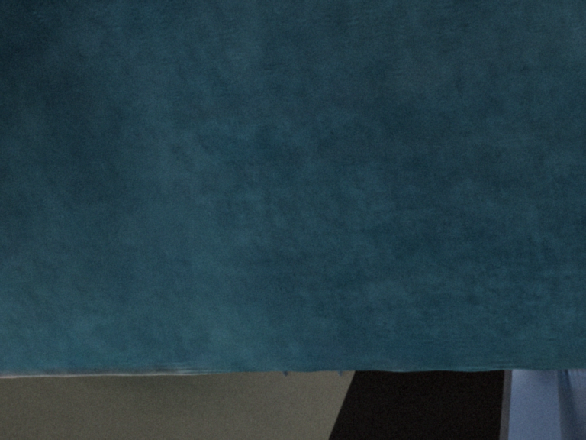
distance from the point at (388,410) to the point at (397,433), in meters? Answer: 0.031
How far away from the viewer does the point at (503,418) sit, in meters? Answer: 0.648
the depth at the point at (376,435), in meters? Answer: 0.589
what depth is the point at (441,438) at
Use meters. Answer: 0.577
The point at (455,392) is how far from the camera, in meters? Answer: 0.629
Find the distance between the point at (441,438) and the point at (355,407). Use meters. Answer: 0.085
